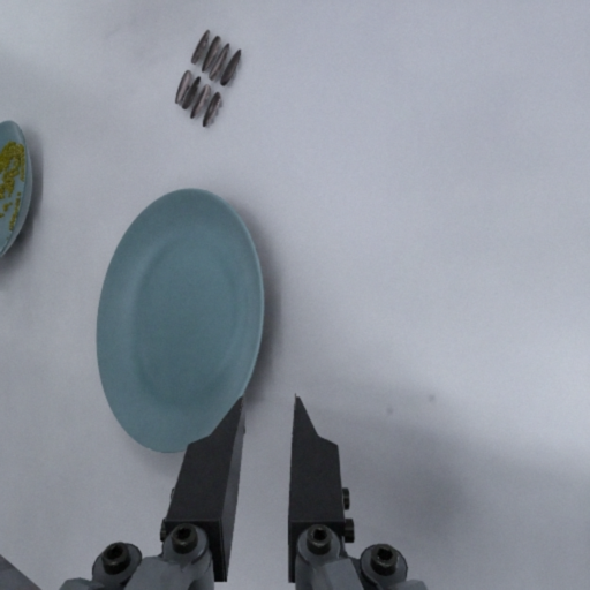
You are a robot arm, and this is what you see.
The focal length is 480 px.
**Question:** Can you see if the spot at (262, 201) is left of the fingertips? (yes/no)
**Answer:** Yes.

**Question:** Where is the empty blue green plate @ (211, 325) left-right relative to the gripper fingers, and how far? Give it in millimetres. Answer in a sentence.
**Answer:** The TCP must translate sideways to align with the empty blue green plate @ (211, 325), by 49 mm to the left.

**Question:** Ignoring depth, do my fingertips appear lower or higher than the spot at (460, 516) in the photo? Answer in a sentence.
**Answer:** In the photo, the fingertips appear higher than the spot at (460, 516).

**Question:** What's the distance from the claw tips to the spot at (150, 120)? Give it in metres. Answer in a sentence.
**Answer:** Measured at the fingertips, my distance to the spot at (150, 120) is 0.341 m.

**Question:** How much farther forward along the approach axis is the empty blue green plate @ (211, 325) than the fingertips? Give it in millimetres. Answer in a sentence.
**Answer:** Measured along the approach axis, the fingertips are short of the empty blue green plate @ (211, 325) by 161 mm.

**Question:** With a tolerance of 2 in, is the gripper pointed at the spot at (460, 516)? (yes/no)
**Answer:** No.

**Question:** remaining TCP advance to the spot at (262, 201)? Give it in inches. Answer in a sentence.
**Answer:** The axial distance from the jaws to the spot at (262, 201) is 7.3 in.

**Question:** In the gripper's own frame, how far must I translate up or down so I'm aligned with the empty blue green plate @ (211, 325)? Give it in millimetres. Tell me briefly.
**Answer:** Shift 53 mm down.

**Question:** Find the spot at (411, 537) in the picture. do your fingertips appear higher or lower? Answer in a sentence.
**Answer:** In the picture, the fingertips appear higher than the spot at (411, 537).

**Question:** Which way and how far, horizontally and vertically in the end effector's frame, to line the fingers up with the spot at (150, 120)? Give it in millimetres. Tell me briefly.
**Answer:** It's 118 mm to the left and 72 mm up.

